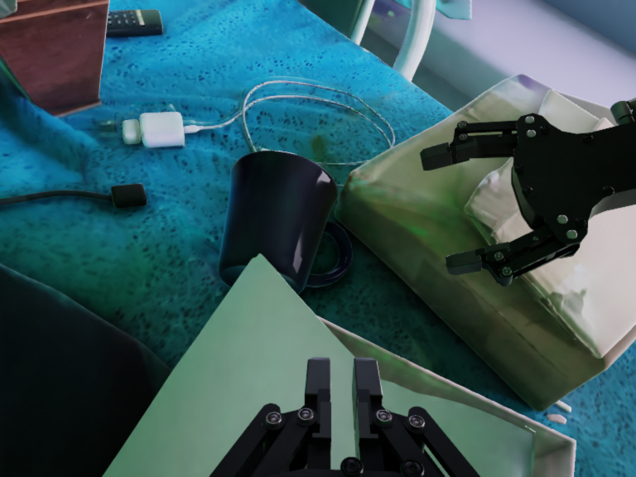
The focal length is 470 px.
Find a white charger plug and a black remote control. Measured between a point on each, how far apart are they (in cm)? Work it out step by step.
White charger plug: pixel (169, 124), depth ≈ 49.4 cm
Black remote control: pixel (125, 20), depth ≈ 59.9 cm
Gap in the image plane ≈ 18.1 cm
Depth gap = 59.9 - 49.4 = 10.5 cm
Total distance = sqrt(gap in the image plane^2 + depth gap^2) = sqrt(18.1^2 + 10.5^2) = 20.9 cm
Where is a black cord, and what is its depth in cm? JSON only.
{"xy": [137, 190], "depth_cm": 44.6}
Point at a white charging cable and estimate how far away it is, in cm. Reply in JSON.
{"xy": [186, 128], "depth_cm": 50.6}
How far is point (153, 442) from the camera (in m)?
0.253
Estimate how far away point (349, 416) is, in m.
0.287
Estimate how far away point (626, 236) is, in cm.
39.3
